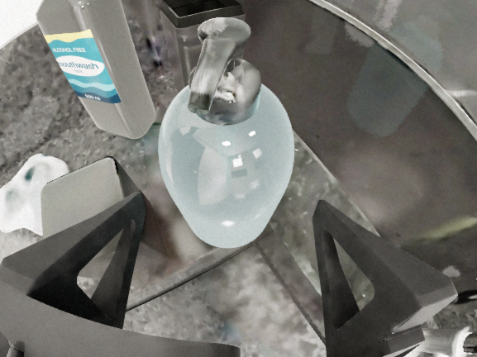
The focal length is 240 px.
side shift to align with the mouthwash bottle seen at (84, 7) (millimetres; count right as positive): -104
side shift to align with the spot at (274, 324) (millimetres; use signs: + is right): 56
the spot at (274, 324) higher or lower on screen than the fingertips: lower
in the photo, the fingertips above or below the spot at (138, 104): below
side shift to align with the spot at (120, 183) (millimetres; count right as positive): -70
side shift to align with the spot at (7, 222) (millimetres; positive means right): -275
